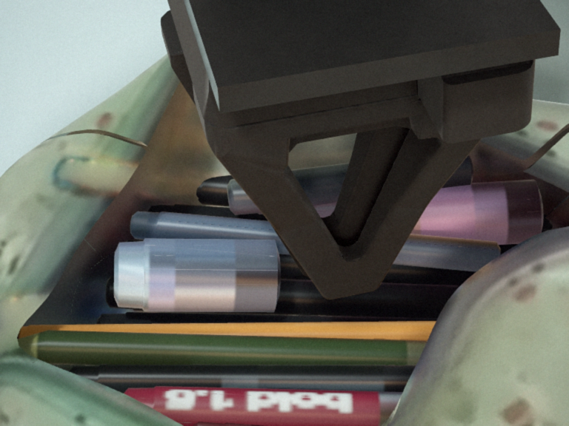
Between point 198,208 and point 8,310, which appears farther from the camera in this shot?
point 198,208

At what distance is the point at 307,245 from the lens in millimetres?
325

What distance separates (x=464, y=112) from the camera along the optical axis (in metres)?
0.27

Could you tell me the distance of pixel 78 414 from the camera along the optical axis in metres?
0.30

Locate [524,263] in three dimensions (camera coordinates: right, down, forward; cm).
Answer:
(5.9, 1.2, 33.2)

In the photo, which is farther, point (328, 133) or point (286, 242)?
point (286, 242)

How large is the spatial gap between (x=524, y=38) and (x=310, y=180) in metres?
0.13

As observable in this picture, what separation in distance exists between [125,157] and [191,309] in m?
0.04

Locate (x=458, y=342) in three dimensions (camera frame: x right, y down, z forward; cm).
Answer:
(4.2, 3.1, 32.4)

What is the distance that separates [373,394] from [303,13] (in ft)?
0.38

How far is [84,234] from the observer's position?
1.127ft

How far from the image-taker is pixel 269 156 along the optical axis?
0.29 m

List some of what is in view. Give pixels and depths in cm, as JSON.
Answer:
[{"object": "short grey cylinder", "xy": [238, 264], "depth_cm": 35.7}]

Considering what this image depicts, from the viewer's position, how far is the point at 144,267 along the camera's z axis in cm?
35.4

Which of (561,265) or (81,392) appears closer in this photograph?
(81,392)

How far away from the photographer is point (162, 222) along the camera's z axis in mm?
375

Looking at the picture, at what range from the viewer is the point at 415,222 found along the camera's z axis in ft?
1.08

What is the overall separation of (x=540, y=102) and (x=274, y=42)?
13.0 cm
